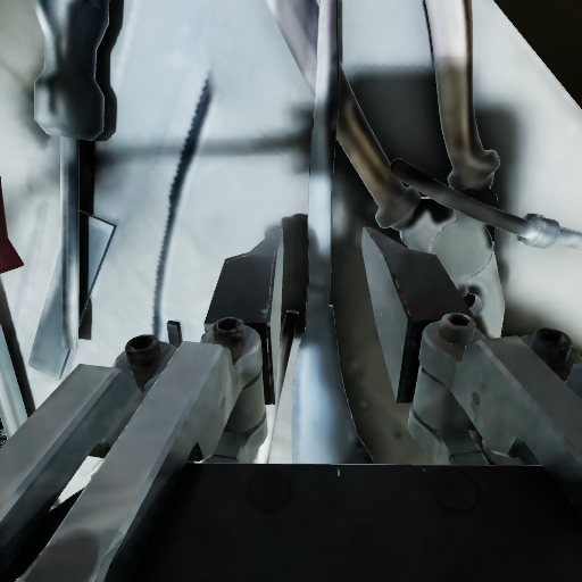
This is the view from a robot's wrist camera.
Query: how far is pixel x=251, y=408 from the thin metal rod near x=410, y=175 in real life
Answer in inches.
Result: 3.8 in
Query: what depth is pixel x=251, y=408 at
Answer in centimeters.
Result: 7.2 cm
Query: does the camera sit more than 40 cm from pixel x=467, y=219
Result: No
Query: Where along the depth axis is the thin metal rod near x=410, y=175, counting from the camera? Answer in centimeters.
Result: 13.7 cm
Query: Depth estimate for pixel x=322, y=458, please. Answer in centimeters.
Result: 18.3 cm
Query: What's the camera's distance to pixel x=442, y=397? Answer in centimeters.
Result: 6.9 cm
